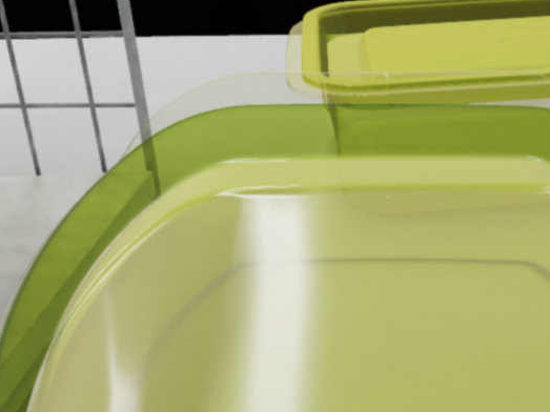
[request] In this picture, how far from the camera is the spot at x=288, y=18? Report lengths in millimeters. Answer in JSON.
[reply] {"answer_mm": 1275}
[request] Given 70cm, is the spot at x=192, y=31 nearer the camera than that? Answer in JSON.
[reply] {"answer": false}
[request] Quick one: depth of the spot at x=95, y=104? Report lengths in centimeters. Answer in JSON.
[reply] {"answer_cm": 32.8}
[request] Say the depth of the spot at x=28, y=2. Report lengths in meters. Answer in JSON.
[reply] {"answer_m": 1.354}
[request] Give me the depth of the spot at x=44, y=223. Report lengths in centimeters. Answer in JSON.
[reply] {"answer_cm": 30.1}
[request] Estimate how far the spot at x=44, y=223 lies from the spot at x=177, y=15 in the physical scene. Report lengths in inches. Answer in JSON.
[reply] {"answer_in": 40.3}
